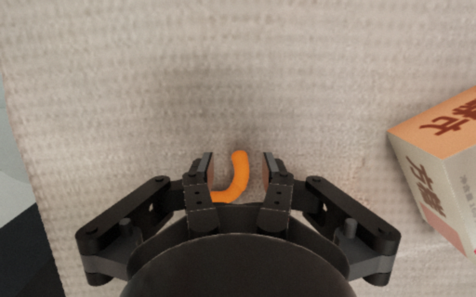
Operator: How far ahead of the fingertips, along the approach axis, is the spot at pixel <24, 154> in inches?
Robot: 1.0
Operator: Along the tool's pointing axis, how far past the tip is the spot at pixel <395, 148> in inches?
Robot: 0.7
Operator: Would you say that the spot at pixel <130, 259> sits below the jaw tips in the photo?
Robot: yes
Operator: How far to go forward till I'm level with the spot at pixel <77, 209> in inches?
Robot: 1.0
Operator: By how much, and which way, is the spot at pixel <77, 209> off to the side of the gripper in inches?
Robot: left 5.8
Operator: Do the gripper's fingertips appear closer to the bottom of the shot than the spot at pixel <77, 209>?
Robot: no
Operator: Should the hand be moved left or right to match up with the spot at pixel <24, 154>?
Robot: left
